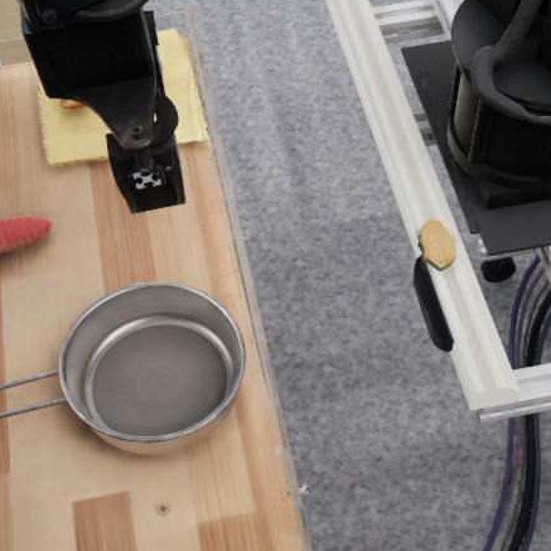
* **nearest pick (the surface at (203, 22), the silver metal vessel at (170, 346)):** the silver metal vessel at (170, 346)
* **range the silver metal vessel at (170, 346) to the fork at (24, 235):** 11.6 cm
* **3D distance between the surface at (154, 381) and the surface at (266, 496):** 9.2 cm
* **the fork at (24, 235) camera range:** 62.9 cm
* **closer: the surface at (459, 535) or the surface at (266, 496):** the surface at (266, 496)
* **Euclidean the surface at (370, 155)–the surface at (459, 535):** 55.2 cm
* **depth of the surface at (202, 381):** 58.1 cm
